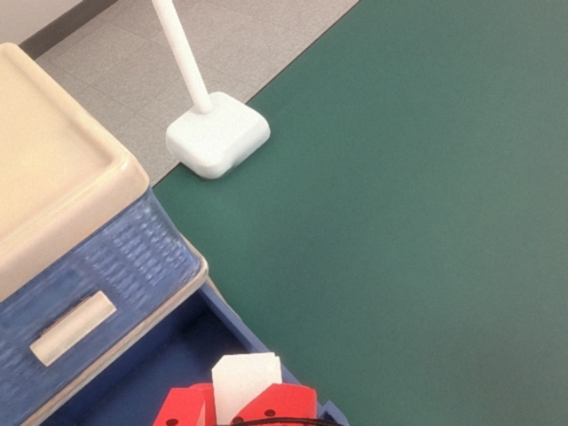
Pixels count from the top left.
<question>Camera-to-spot at pixel [178, 129] range, in centimetres? Answer in JSON.</question>
<answer>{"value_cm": 42.9}</answer>
<question>What's the depth of the spot at pixel [464, 195] in this frame, in centimetres? Answer in JSON.</question>
<answer>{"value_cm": 35.7}</answer>
<question>Checking: how far is the spot at pixel [409, 351] from my camera right now, in centimetres? Answer in JSON.</question>
<answer>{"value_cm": 30.0}</answer>
<question>How far off is the spot at pixel [386, 59] from whoever took this picture, in centimetres? Answer in JSON.</question>
<answer>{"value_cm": 46.1}</answer>
<question>Check whether the distance from the camera to the spot at pixel [327, 217] exceeds 30 cm. Answer in JSON.</question>
<answer>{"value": true}</answer>
<question>So which is further, the spot at pixel [330, 374] or the spot at pixel [275, 276]? Answer in JSON.</question>
<answer>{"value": "spot at pixel [275, 276]"}</answer>
<question>Give me the direct distance from the spot at pixel [330, 374] to the spot at pixel [464, 195]. Measure in centimetres. Answer in JSON.</question>
<answer>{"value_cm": 15.9}</answer>
